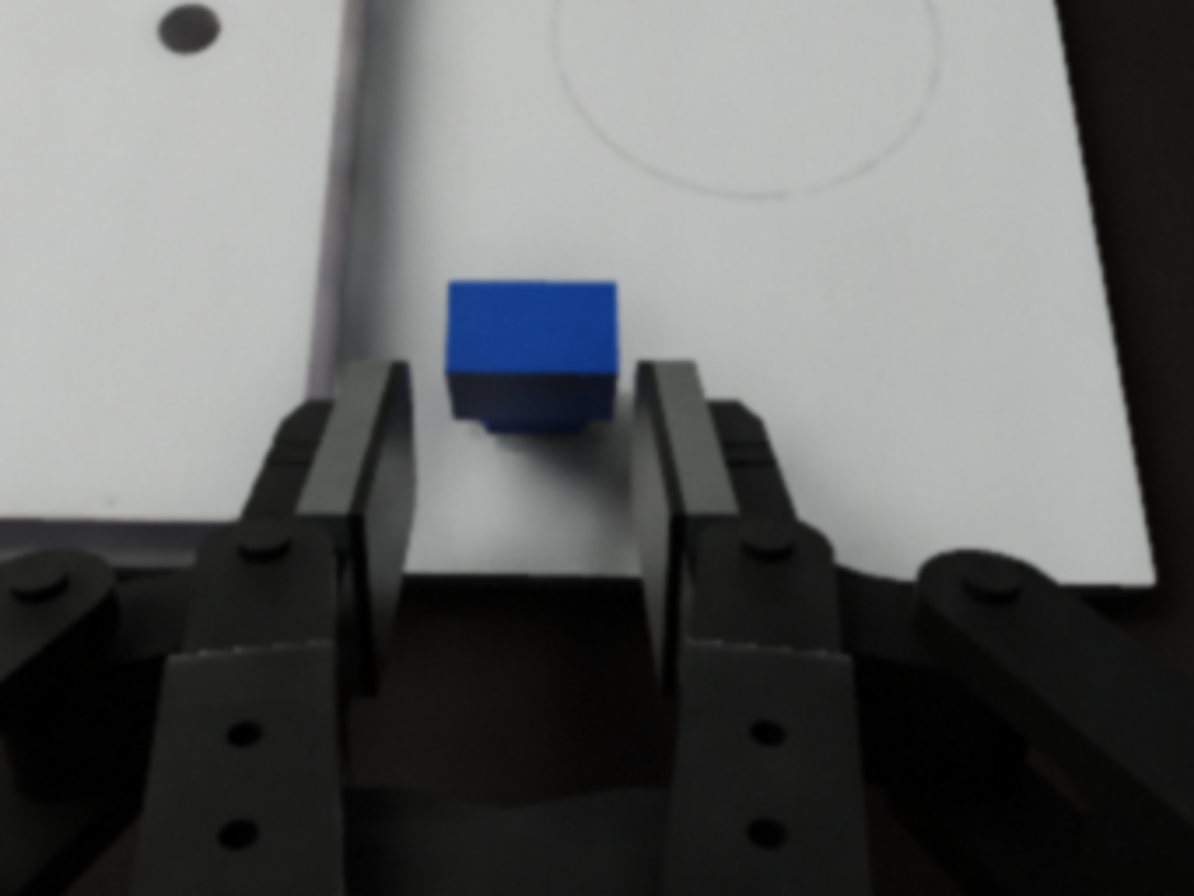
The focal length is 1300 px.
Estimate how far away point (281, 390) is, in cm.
16.8
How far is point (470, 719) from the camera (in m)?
0.172
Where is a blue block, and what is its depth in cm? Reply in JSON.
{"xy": [568, 337], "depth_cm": 15.8}
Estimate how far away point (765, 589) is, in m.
0.111
